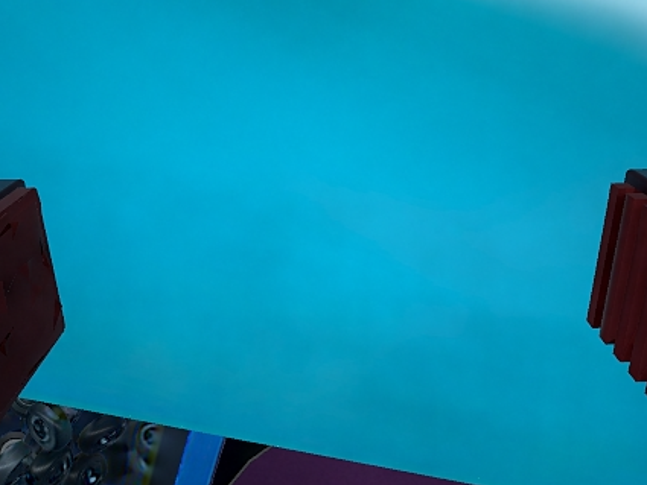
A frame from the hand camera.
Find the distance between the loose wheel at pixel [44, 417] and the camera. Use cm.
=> 38.8 cm
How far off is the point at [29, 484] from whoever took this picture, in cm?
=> 39.7 cm
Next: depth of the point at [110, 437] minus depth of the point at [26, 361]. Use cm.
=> 36.3 cm
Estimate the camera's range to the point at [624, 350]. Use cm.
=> 7.4 cm
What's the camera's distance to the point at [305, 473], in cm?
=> 68.8 cm
